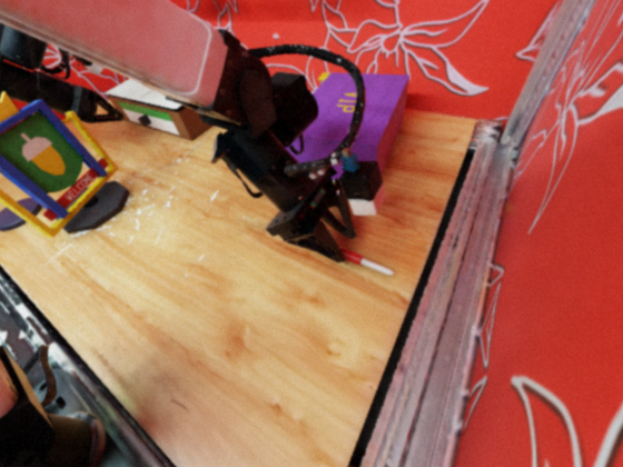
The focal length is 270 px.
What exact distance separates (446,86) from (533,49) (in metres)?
0.142

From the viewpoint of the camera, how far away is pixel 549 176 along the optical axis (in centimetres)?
30.6

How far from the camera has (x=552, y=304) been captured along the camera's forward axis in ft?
0.681

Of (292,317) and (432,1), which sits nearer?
(292,317)

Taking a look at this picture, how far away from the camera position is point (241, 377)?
30.7 centimetres

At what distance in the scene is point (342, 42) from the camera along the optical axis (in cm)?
59.9

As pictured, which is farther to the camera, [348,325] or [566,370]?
[348,325]

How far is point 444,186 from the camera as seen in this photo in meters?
0.451

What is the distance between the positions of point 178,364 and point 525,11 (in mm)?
732

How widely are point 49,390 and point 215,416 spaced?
154mm

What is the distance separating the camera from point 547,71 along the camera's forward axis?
0.457 m

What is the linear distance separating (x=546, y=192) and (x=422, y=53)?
0.413 m

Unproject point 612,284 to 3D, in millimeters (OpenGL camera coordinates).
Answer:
(156, -25, -150)

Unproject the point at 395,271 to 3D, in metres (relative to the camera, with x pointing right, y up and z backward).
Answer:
(0.108, -0.047, -0.366)

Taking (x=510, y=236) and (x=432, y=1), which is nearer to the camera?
(x=510, y=236)

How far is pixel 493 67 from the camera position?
1.658ft

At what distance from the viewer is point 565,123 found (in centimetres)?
30.9
